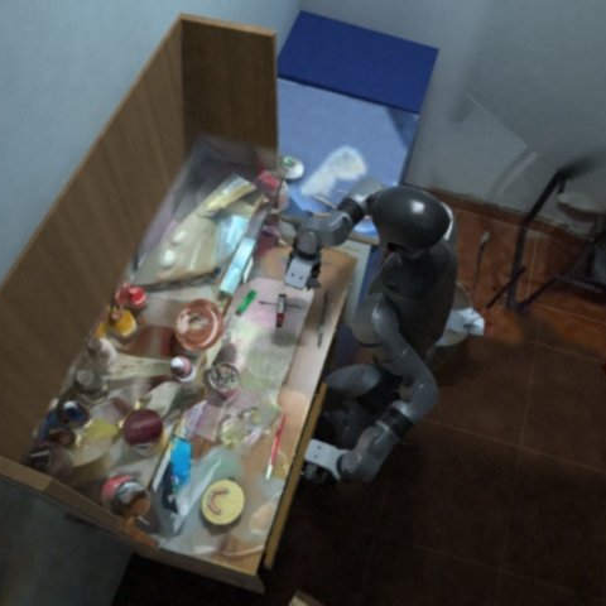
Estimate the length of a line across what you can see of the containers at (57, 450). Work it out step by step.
Physical size ~ 6.6 cm
Endpoints: (39, 442), (73, 457)
Apparent size = sqrt((73 - 39)**2 + (457 - 442)**2) = 37 px
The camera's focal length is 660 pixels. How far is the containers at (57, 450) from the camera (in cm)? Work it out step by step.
Depth = focal length * physical size / apparent size = 660 * 6.6 / 37 = 117.7 cm
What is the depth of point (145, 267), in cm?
129.9
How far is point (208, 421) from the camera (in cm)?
148.0
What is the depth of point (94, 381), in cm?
114.1
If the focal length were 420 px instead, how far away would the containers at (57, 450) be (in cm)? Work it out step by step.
Depth = focal length * physical size / apparent size = 420 * 6.6 / 37 = 74.9 cm
